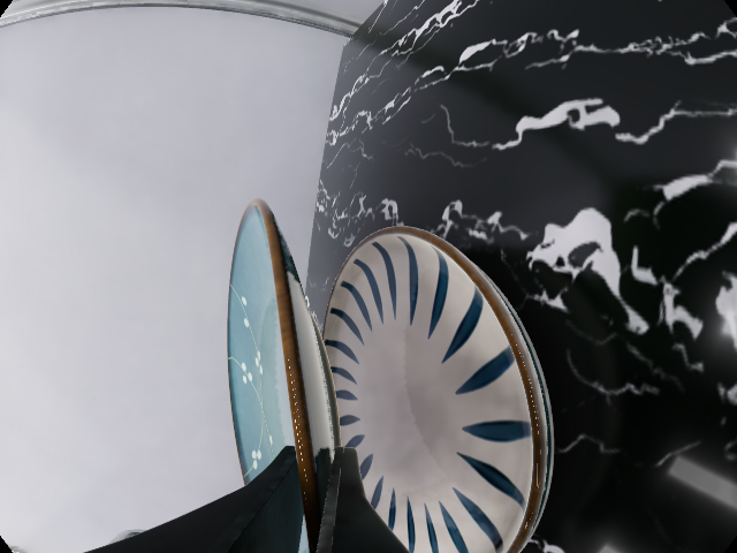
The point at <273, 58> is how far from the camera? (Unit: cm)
34.4cm
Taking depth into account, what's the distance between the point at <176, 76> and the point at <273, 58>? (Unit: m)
0.136m
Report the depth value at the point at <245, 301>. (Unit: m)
0.210m
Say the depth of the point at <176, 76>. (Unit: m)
0.295m
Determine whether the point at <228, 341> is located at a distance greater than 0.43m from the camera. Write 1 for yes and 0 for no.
0
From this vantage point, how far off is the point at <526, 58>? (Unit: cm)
11.2cm
